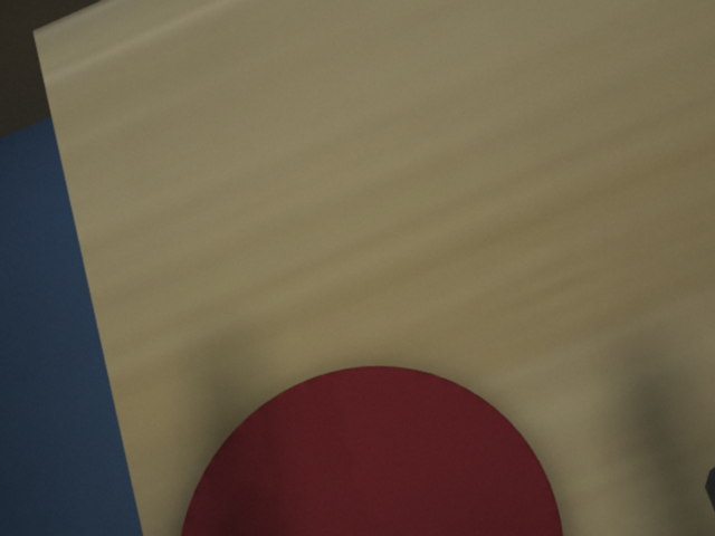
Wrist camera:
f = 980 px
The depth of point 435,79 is 28.3 centimeters.
